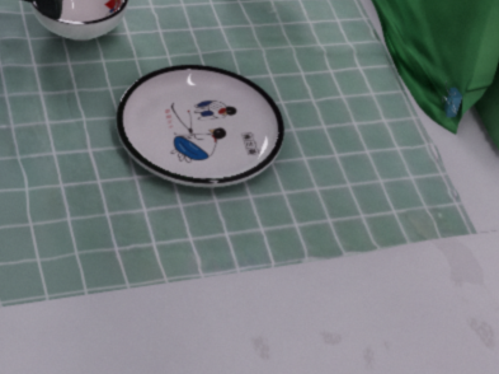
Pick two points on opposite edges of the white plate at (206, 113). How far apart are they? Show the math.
Actual size ≈ 18.6 cm
Edge pixels: (116, 125), (284, 125)
Size in the image = 284 - 116 = 168 px
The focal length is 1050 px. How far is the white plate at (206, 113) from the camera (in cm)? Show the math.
Distance from the camera = focal length * actual size / size in the image = 1050 * 18.6 / 168 = 116.2 cm
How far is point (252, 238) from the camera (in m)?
1.116
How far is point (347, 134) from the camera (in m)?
1.242
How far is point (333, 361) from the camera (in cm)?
104.0
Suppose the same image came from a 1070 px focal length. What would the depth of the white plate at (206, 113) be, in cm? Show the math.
Distance from the camera = focal length * actual size / size in the image = 1070 * 18.6 / 168 = 118.5 cm
